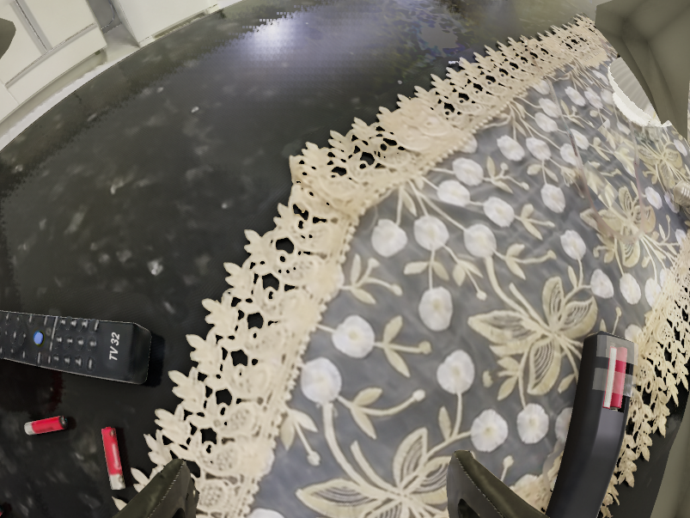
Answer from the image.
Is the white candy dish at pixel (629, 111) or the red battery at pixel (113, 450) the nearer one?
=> the red battery
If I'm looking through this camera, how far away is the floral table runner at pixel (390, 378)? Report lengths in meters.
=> 0.218 meters
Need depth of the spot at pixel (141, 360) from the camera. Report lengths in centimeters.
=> 20.7 centimeters
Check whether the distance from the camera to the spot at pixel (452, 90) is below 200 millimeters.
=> no
